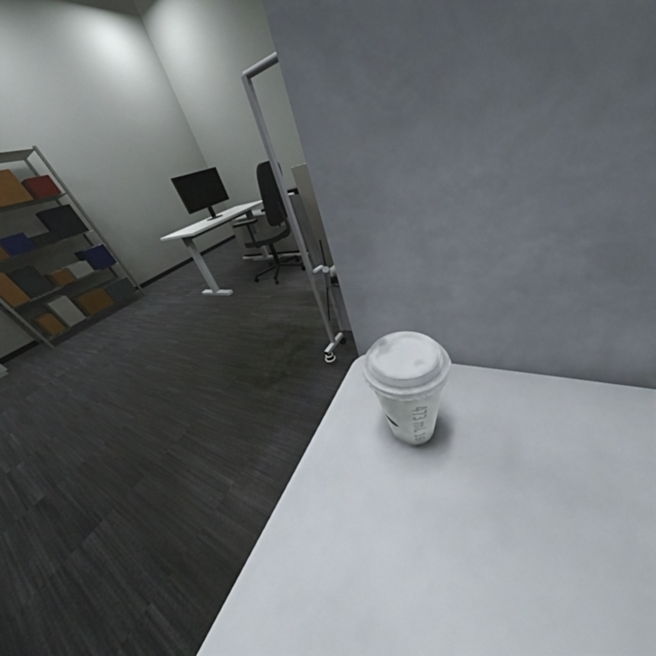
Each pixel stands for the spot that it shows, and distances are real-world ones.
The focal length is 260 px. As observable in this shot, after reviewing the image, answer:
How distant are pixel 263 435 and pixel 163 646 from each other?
686 mm

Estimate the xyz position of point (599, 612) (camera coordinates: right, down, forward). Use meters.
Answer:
(0.197, 0.207, 0.188)

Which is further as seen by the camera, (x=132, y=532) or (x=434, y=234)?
(x=132, y=532)

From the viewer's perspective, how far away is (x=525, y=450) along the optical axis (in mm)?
283

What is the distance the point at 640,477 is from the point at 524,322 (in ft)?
0.566

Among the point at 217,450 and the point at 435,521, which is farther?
the point at 217,450

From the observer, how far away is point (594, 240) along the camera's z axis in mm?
244

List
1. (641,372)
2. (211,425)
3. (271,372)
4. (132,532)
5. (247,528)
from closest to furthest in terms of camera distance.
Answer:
(641,372), (247,528), (132,532), (211,425), (271,372)

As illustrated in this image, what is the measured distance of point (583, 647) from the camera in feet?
0.584

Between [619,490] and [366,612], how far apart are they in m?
0.253

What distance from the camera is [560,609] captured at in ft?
0.634

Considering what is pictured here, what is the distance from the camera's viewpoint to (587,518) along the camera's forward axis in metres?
0.228

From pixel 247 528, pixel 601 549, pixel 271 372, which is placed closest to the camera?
pixel 601 549

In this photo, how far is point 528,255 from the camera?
27.4 cm

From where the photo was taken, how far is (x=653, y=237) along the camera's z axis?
22.6 cm

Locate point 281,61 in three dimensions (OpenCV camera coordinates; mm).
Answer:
(-48, -273, 265)

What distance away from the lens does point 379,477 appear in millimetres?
299

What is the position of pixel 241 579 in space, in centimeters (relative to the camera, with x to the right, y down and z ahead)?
(-8.6, 25.0, 25.6)

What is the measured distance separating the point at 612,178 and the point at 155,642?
4.732 feet

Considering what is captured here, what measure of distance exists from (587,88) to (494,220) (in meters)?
0.103

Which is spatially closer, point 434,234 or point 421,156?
point 421,156

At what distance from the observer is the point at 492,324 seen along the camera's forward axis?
33.8 centimetres

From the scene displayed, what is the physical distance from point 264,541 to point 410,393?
0.225m
